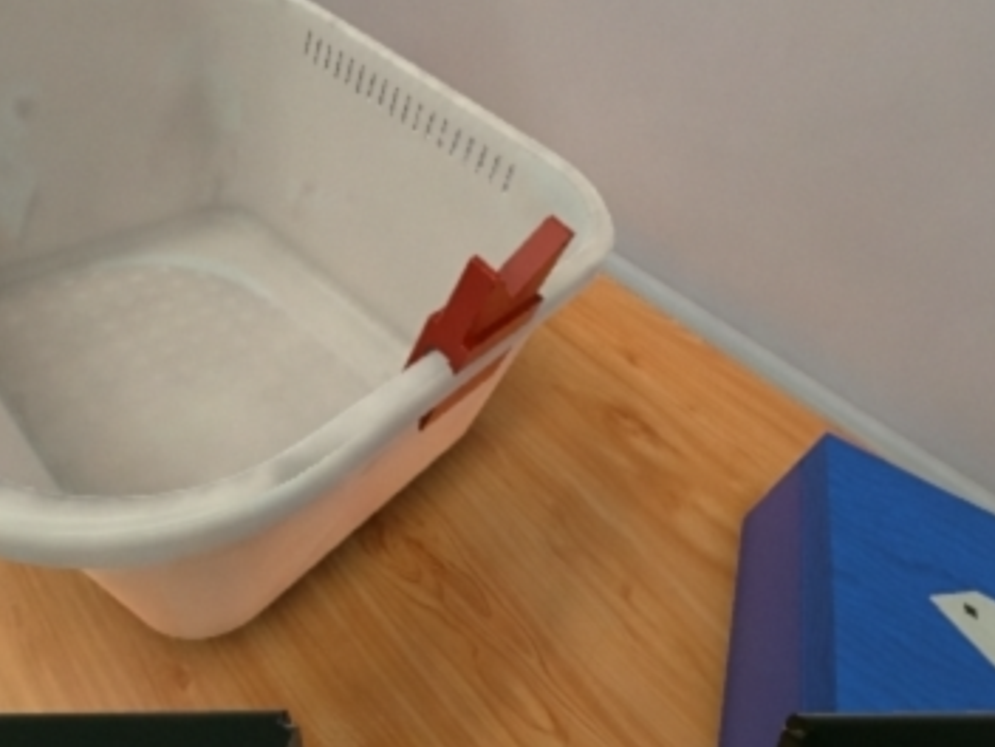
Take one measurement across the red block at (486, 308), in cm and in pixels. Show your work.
Physical size ≈ 5.7 cm
Endpoints: (446, 364), (553, 215)
Size in pixels = √((553 − 446)² + (364 − 215)²) = 183 px
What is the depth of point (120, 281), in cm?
39.4
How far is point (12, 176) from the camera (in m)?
0.350
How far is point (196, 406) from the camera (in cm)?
33.3
